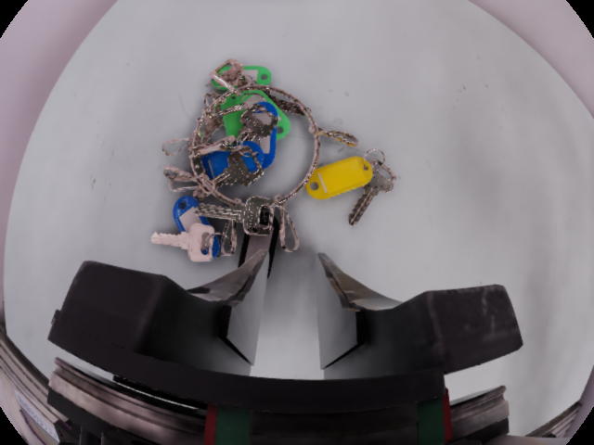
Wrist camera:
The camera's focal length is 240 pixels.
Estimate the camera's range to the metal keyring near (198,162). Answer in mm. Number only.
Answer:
144
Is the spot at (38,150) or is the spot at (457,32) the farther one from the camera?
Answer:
spot at (457,32)
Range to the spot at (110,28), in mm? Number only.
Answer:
170
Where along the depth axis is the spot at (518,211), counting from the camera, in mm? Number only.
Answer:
169
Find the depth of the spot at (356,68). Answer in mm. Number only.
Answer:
173
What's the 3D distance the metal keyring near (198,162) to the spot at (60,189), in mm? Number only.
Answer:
162
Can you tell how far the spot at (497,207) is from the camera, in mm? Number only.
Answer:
168
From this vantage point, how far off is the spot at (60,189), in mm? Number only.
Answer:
149
